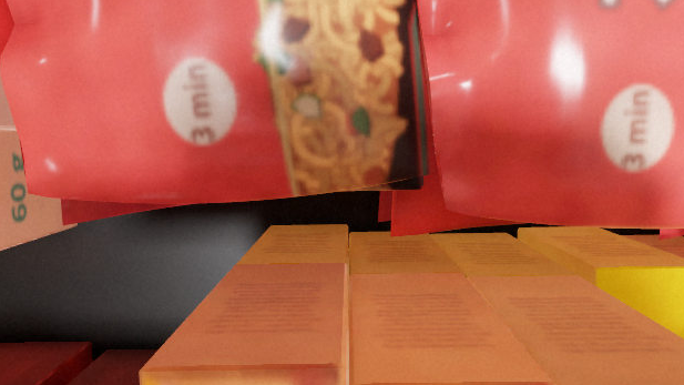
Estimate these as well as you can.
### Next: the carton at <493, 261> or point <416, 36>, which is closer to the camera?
point <416, 36>

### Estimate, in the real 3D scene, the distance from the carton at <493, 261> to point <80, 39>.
approximately 17.8 centimeters

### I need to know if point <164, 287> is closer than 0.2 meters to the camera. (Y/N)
N

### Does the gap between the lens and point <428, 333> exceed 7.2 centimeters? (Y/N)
Y

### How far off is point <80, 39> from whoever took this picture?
approximately 19.4 centimeters

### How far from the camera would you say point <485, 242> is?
approximately 31.3 centimeters

